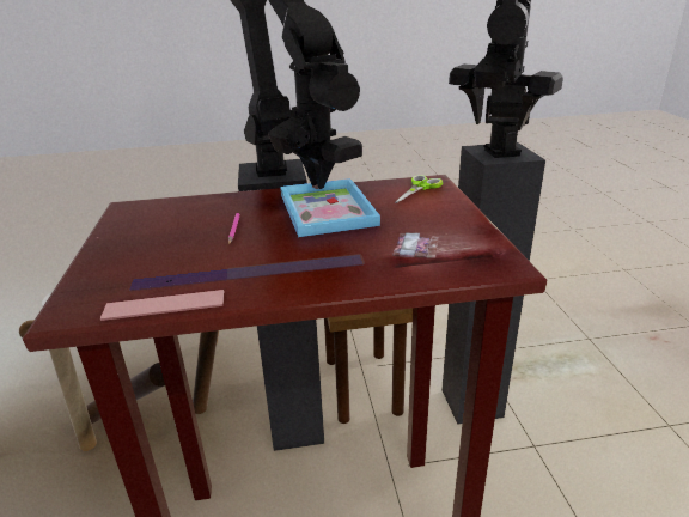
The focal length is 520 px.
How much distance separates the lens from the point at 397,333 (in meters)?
1.38

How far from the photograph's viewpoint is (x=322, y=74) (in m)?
0.80

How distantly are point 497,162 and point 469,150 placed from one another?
9.8 cm

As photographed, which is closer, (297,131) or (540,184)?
(297,131)

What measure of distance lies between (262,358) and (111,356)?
60.8cm

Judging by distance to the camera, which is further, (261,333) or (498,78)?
(261,333)

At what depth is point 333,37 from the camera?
2.756 ft

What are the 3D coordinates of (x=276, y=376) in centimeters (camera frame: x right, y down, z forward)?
(-16.8, 29.3, 130.4)

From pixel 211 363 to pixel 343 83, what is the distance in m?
0.90

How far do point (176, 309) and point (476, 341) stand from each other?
0.44 metres

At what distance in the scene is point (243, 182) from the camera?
42.12 inches

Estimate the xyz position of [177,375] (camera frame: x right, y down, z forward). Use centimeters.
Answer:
(-35.3, 24.7, 110.7)

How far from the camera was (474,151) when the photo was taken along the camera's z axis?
1.20 m

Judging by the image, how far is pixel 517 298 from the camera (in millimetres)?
1306

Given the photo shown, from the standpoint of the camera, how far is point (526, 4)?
2.793 ft

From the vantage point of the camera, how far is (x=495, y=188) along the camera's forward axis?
3.775 ft

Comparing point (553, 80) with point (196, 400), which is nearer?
point (553, 80)
